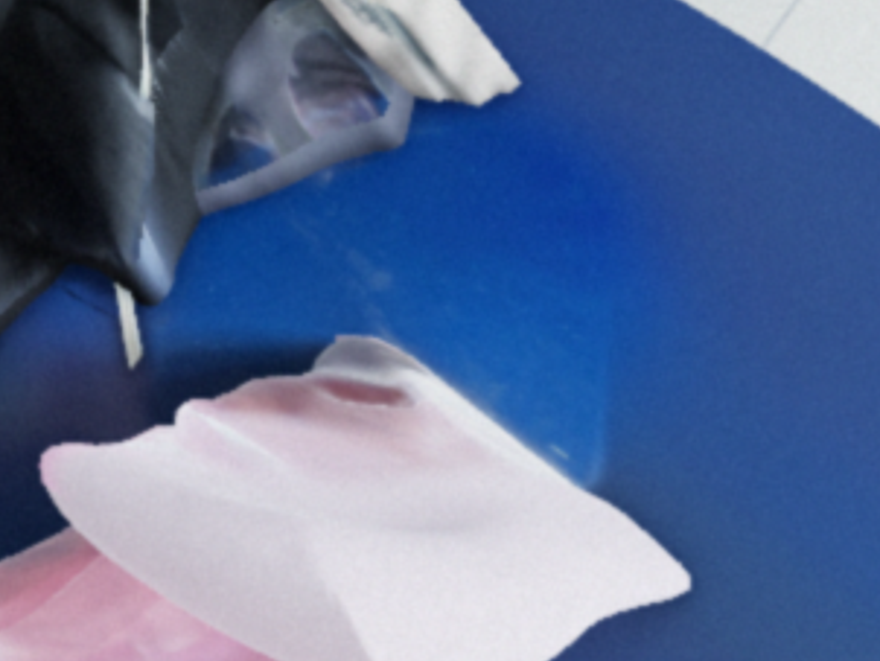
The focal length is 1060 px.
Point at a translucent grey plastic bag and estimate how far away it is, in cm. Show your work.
Location: (304, 68)
Opposite edges: (198, 200), (361, 49)
Apparent span = √((361 - 198)² + (200 - 49)²) = 222 px
Actual span ≈ 13.0 cm
Depth = focal length × actual span / apparent span = 1060 × 13.0 / 222 = 62.1 cm
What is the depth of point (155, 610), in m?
0.37
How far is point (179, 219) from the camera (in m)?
0.58
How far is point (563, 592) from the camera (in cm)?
38.5
